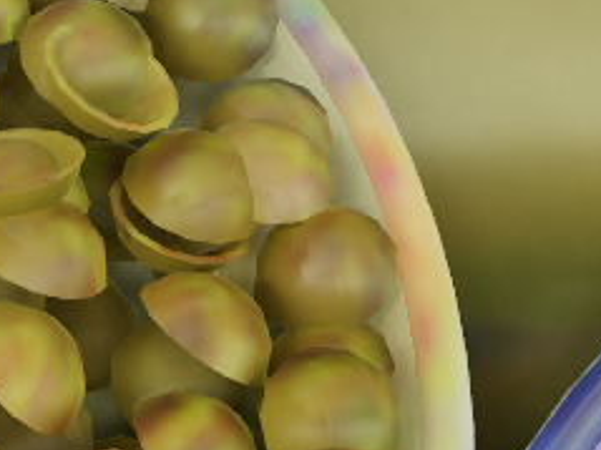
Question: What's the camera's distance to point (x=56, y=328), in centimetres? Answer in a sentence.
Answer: The estimated depth of point (x=56, y=328) from the camera is 22.6 centimeters.

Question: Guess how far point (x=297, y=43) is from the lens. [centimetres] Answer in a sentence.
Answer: As far as I can tell, point (x=297, y=43) is 25.6 centimeters from the camera.

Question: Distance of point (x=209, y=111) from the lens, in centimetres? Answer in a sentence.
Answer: The photo places point (x=209, y=111) at a depth of 25.2 centimeters.

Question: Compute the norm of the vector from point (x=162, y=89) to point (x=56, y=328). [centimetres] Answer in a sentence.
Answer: Point (x=56, y=328) lies at a distance from point (x=162, y=89) of about 3.3 centimeters.

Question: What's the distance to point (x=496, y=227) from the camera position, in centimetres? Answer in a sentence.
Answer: Relative to the camera, point (x=496, y=227) sits at a depth of 27.6 centimeters.

